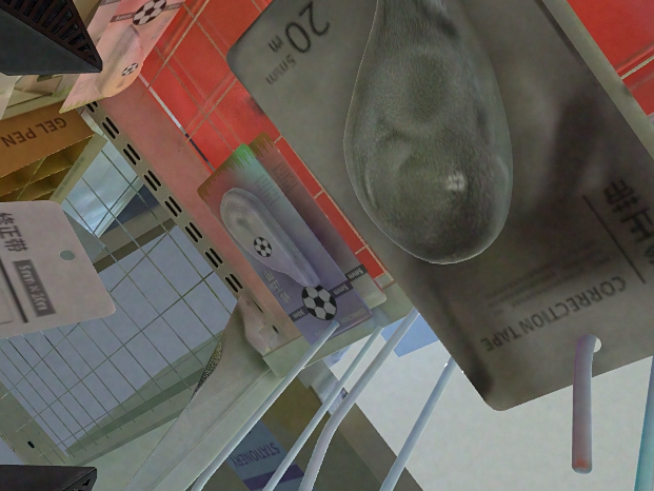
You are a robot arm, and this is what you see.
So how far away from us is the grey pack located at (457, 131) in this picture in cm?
17.6 cm
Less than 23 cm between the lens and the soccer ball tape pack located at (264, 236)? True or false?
False
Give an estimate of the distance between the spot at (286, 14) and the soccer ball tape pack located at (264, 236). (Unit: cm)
28.3 cm
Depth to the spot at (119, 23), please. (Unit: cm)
50.5 cm
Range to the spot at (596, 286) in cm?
18.7 cm
